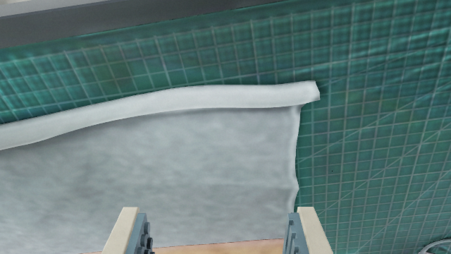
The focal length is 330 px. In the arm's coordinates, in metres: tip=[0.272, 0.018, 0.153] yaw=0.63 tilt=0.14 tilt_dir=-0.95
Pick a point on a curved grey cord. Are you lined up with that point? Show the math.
Curved grey cord: at (434, 243)
Where the gripper would land: (222, 57)
Gap right in the picture ≈ 0.184 m
Gap up in the picture ≈ -0.176 m
Picture right, in the arm's axes = (cos(yaw), sin(yaw)) = (cos(0.63), sin(0.63)) = (0.808, 0.589)
Picture up, in the arm's axes = (-sin(yaw), cos(yaw)) = (-0.589, 0.808)
Move = gap right × picture right + gap up × picture up = 0.184 × (0.808, 0.589) + (-0.176) × (-0.589, 0.808) = (0.252, -0.034) m
Goal = tip + move = (0.272, 0.018) + (0.252, -0.034) = (0.524, -0.016) m
Distance to move = √(0.252² + (-0.034)²) = 0.254 m
Lined up (within 0.02 m)? 0.254 ≥ 0.02, so no
